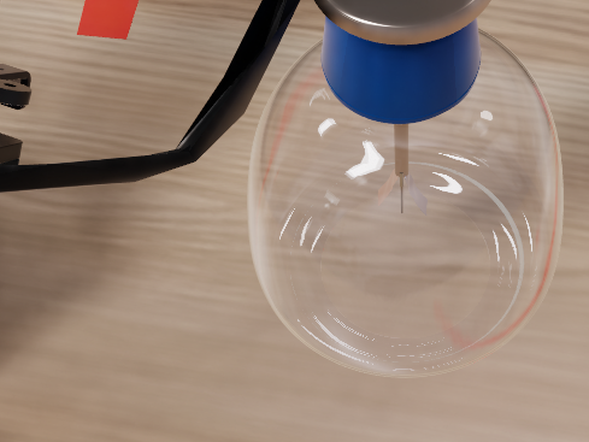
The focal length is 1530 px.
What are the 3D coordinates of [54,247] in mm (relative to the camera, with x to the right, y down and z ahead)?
(-81, 9, 514)

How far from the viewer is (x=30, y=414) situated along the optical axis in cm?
48.2

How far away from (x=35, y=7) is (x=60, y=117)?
5.2cm

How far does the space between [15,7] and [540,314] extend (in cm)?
22.8

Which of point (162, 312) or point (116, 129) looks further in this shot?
point (116, 129)

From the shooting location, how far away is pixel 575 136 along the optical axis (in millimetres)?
521

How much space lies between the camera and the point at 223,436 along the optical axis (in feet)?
1.554

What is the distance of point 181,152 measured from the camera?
357 mm

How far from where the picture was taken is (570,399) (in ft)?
1.547

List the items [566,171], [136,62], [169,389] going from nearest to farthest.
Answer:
[169,389] → [566,171] → [136,62]

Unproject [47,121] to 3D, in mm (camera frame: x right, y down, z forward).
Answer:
(-87, -35, 541)

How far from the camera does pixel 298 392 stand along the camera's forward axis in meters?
0.480

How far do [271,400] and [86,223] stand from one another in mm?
93

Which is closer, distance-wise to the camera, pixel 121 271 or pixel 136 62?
pixel 121 271

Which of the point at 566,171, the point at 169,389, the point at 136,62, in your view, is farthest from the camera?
the point at 136,62

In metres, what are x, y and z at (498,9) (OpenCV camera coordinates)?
(0.074, -0.077, 0.552)

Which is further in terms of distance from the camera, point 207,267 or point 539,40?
point 539,40

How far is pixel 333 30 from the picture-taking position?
15.06 inches

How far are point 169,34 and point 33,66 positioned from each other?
0.166ft

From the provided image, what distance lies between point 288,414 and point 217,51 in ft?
0.478

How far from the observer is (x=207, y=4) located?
1.848ft

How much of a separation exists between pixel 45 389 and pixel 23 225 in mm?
63

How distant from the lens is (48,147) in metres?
0.535
